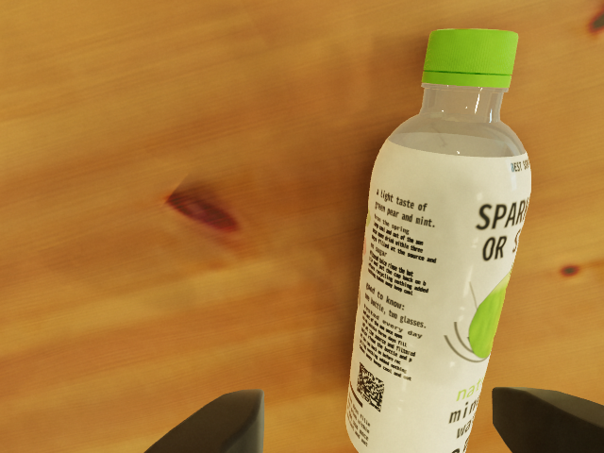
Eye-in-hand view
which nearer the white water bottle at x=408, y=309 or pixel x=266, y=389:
white water bottle at x=408, y=309
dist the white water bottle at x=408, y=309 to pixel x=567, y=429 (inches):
2.5
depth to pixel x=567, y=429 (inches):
4.3
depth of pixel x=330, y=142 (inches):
7.6
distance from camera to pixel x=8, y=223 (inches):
8.0
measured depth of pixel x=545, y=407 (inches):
4.7
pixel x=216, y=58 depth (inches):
7.0
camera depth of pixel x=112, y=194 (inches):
7.8
